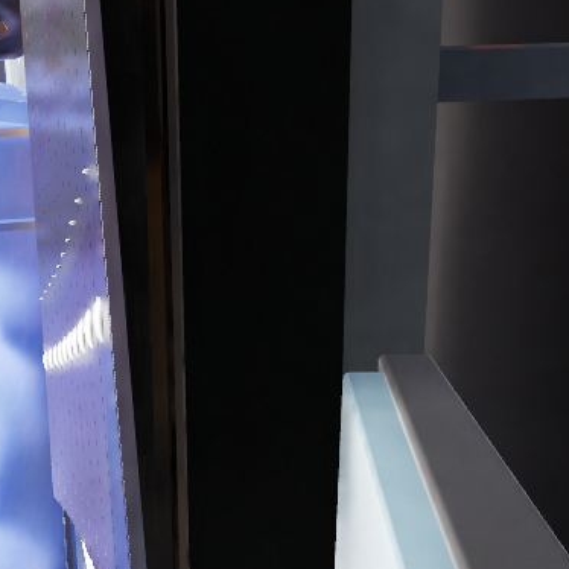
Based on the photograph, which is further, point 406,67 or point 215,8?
point 406,67

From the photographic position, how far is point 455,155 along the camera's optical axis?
5.883 feet

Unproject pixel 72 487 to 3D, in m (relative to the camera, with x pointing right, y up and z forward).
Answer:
(-0.032, -0.031, 0.156)

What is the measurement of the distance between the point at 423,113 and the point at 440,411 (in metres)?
0.15

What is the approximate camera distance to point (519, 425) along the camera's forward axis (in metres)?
1.64

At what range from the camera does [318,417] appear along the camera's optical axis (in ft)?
0.52

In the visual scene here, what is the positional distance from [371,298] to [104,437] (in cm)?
13.8

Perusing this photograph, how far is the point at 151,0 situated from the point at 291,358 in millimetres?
54

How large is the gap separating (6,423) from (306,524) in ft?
0.88

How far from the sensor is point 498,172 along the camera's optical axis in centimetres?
164.9

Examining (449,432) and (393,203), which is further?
(393,203)

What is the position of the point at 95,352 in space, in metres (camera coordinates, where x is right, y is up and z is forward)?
(-0.017, -0.006, 0.092)

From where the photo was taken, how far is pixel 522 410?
5.333 feet

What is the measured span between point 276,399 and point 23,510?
11.37 inches

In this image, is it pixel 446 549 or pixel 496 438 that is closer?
pixel 446 549

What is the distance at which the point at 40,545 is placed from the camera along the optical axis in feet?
1.37

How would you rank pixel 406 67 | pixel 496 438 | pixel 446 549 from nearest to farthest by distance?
pixel 446 549 < pixel 406 67 < pixel 496 438

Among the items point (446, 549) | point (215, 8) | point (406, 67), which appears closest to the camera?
point (446, 549)

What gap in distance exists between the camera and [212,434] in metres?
0.15

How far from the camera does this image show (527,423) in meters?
1.61

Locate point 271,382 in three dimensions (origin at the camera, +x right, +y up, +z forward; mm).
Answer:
(-2, -14, 153)

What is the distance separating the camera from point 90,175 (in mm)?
82

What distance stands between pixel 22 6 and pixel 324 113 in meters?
0.09
